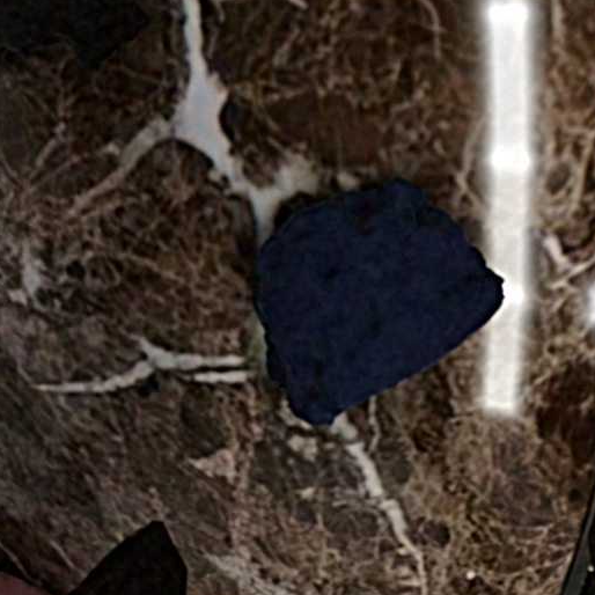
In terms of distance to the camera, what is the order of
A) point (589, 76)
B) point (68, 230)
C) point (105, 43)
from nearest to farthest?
point (105, 43) → point (589, 76) → point (68, 230)

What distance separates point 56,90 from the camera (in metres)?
0.121

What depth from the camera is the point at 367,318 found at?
118mm

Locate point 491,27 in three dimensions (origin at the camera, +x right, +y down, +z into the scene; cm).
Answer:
(4.3, -6.2, 10.7)

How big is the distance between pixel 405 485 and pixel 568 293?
0.079 meters

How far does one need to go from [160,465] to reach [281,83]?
4.80 inches

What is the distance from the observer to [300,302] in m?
0.115

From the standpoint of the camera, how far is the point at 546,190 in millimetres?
122

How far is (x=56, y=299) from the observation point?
145 millimetres

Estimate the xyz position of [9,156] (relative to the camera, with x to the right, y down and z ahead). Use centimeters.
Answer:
(-7.8, -3.6, 12.9)

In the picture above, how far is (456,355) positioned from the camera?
144 mm

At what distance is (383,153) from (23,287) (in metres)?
0.107

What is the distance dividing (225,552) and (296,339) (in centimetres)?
10.9

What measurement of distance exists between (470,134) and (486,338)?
5.5 centimetres

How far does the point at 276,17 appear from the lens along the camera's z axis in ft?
0.364

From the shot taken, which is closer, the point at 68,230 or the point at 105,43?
the point at 105,43

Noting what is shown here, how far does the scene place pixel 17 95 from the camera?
0.400 ft

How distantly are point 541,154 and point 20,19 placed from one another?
4.64 inches

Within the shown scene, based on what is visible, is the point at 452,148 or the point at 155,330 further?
the point at 155,330

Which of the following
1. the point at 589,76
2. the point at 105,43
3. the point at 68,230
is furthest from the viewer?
the point at 68,230

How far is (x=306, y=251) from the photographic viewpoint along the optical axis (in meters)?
0.113

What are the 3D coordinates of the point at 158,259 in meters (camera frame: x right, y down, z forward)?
(-0.036, -0.009, 0.138)

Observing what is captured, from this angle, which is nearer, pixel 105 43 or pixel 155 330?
pixel 105 43
